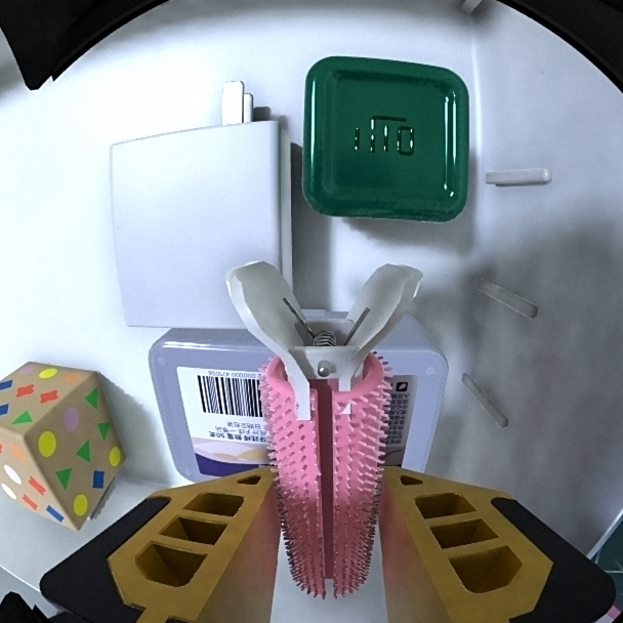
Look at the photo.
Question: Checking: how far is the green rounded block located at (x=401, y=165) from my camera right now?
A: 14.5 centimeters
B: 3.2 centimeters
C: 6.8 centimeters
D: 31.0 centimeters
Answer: C

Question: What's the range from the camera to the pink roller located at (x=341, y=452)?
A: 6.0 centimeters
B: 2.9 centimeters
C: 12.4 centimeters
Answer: A

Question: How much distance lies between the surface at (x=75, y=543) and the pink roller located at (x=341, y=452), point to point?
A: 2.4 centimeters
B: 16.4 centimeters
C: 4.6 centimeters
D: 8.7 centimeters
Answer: B

